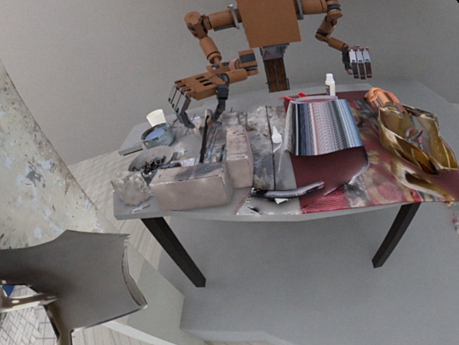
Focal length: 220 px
The real-world width of the sooty brick at (213, 189) is close to 13.0 centimetres.
The camera is separated from the brown container at (436, 161) by 38.0 centimetres.
The maximum extent of the sooty brick at (213, 189) is roughly 23.6 centimetres.
